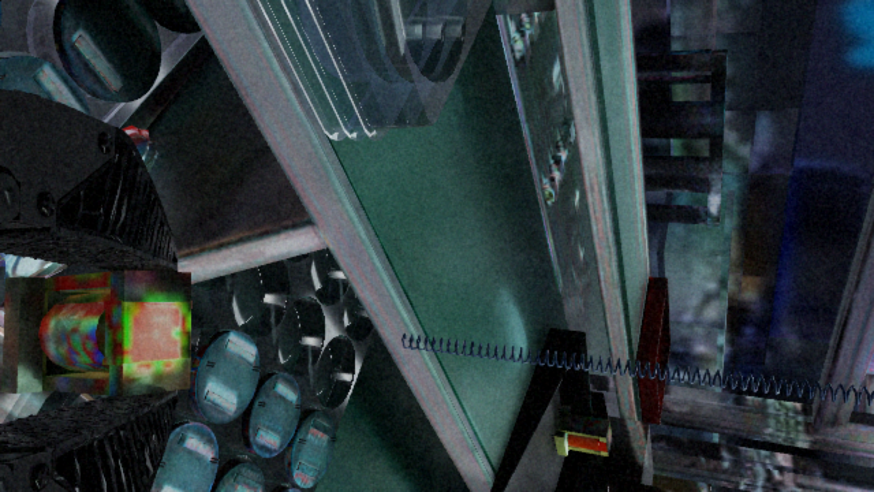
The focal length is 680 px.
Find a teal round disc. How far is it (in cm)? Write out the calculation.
Pixel: (273, 427)
Edge pixels: (258, 454), (285, 373)
Size in pixels = √((285 − 258)² + (454 − 373)²) = 85 px
Real size ≈ 6.0 cm
Depth = focal length × real size / size in pixels = 680 × 6.0 / 85 = 48.0 cm
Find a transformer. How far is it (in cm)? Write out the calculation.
Pixel: (153, 321)
Edge pixels: (4, 333), (190, 333)
Size in pixels = 190 − 4 = 186 px
Real size ≈ 5.3 cm
Depth = focal length × real size / size in pixels = 680 × 5.3 / 186 = 19.4 cm
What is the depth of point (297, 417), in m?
0.53
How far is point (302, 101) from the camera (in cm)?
25.7
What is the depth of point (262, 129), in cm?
27.2
